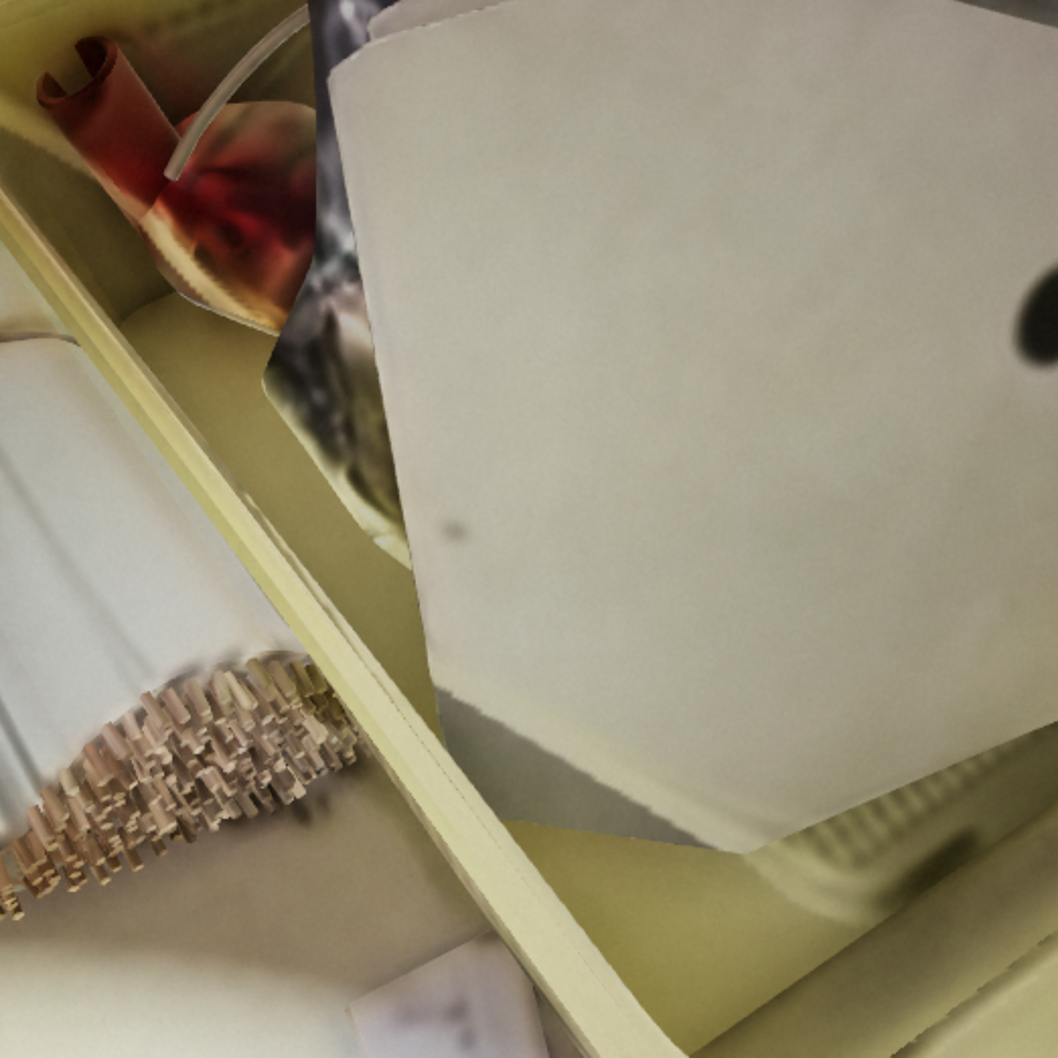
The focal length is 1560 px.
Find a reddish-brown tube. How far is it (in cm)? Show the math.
Pixel: (114, 108)
Endpoints: (81, 159), (155, 102)
Apparent size = sqrt((155 - 81)**2 + (159 - 102)**2) = 93 px
Physical size ~ 1.6 cm
Distance from the camera = focal length * physical size / apparent size = 1560 * 1.6 / 93 = 26.8 cm
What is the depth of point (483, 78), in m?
0.16
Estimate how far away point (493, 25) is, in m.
0.16
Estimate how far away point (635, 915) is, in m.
0.23
